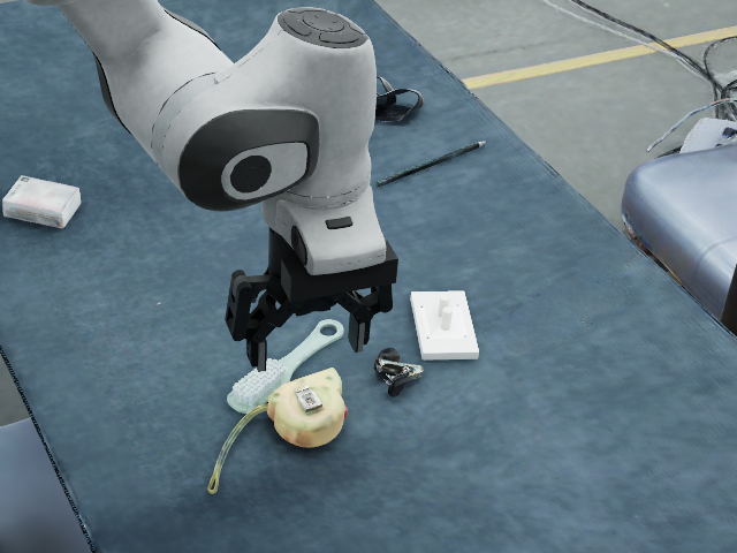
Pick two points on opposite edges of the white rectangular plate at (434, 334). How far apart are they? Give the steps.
Physical size ≈ 6.2 cm
Opposite edges: (416, 330), (470, 320)
Size in the image = sqrt((470 - 416)^2 + (330 - 320)^2) = 55 px
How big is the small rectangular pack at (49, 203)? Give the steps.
Physical size ≈ 7.9 cm
Opposite edges: (6, 194), (77, 209)
Size in the image = sqrt((77 - 6)^2 + (209 - 194)^2) = 73 px
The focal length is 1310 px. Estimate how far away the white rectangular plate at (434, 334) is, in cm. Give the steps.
Depth = focal length * physical size / size in the image = 1310 * 6.2 / 55 = 147.7 cm
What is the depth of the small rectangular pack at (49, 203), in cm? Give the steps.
Depth = focal length * physical size / size in the image = 1310 * 7.9 / 73 = 141.8 cm
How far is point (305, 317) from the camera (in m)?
1.401
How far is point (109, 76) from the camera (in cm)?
100.6
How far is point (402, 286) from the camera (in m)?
1.453
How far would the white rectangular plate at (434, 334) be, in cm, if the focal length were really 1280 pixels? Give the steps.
Depth = focal length * physical size / size in the image = 1280 * 6.2 / 55 = 144.3 cm
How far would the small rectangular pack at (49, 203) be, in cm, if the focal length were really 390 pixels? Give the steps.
Depth = focal length * physical size / size in the image = 390 * 7.9 / 73 = 42.2 cm
